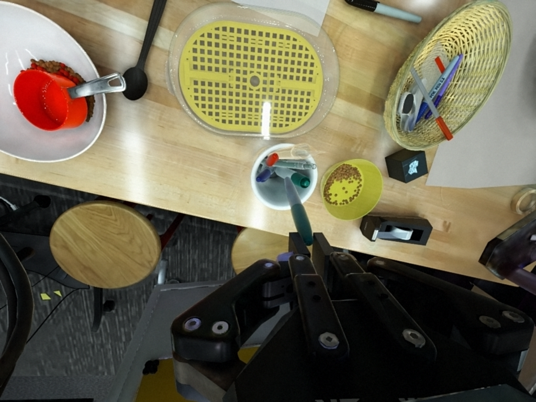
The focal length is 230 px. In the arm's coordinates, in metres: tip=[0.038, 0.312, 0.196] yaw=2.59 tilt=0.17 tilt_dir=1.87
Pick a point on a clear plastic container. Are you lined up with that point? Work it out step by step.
Clear plastic container: pixel (280, 95)
Going straight down, the gripper lands at: (259, 170)
Offset right in the image ≈ 0.025 m
Offset up in the image ≈ 0.120 m
Image right, in the arm's axes = (cos(yaw), sin(yaw)) = (cos(2.59), sin(2.59)) = (-0.852, 0.524)
Image up, in the arm's axes = (-sin(yaw), cos(yaw)) = (-0.524, -0.852)
Move = offset right · image right + offset up · image up = 0.025 · (-0.852, 0.524) + 0.120 · (-0.524, -0.852) = (-0.084, -0.089) m
New position = tip + move = (0.038, 0.312) + (-0.084, -0.089) = (-0.046, 0.223) m
Length of the move = √((-0.084)² + (-0.089)²) = 0.122 m
Lined up (within 0.02 m)? 0.122 ≥ 0.02, so no
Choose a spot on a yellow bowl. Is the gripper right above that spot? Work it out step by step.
Yellow bowl: pixel (360, 203)
Going straight down, the gripper lands at: (259, 170)
Offset right in the image ≈ 0.209 m
Offset up in the image ≈ -0.075 m
Image right, in the arm's axes = (cos(yaw), sin(yaw)) = (cos(2.59), sin(2.59)) = (-0.852, 0.524)
Image up, in the arm's axes = (-sin(yaw), cos(yaw)) = (-0.524, -0.852)
Move = offset right · image right + offset up · image up = 0.209 · (-0.852, 0.524) + (-0.075) · (-0.524, -0.852) = (-0.139, 0.173) m
New position = tip + move = (0.038, 0.312) + (-0.139, 0.173) = (-0.101, 0.485) m
Length of the move = √((-0.139)² + 0.173²) = 0.222 m
Lined up (within 0.02 m)? 0.222 ≥ 0.02, so no
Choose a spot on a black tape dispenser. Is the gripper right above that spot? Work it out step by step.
Black tape dispenser: pixel (381, 226)
Going straight down, the gripper lands at: (259, 170)
Offset right in the image ≈ 0.250 m
Offset up in the image ≈ -0.121 m
Image right, in the arm's axes = (cos(yaw), sin(yaw)) = (cos(2.59), sin(2.59)) = (-0.852, 0.524)
Image up, in the arm's axes = (-sin(yaw), cos(yaw)) = (-0.524, -0.852)
Move = offset right · image right + offset up · image up = 0.250 · (-0.852, 0.524) + (-0.121) · (-0.524, -0.852) = (-0.150, 0.234) m
New position = tip + move = (0.038, 0.312) + (-0.150, 0.234) = (-0.112, 0.546) m
Length of the move = √((-0.150)² + 0.234²) = 0.278 m
Lined up (within 0.02 m)? 0.278 ≥ 0.02, so no
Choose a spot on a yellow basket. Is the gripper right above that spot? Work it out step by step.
Yellow basket: pixel (400, 80)
Going straight down, the gripper lands at: (259, 170)
Offset right in the image ≈ 0.214 m
Offset up in the image ≈ 0.144 m
Image right, in the arm's axes = (cos(yaw), sin(yaw)) = (cos(2.59), sin(2.59)) = (-0.852, 0.524)
Image up, in the arm's axes = (-sin(yaw), cos(yaw)) = (-0.524, -0.852)
Move = offset right · image right + offset up · image up = 0.214 · (-0.852, 0.524) + 0.144 · (-0.524, -0.852) = (-0.258, -0.011) m
New position = tip + move = (0.038, 0.312) + (-0.258, -0.011) = (-0.220, 0.301) m
Length of the move = √((-0.258)² + (-0.011)²) = 0.258 m
Lined up (within 0.02 m)? 0.258 ≥ 0.02, so no
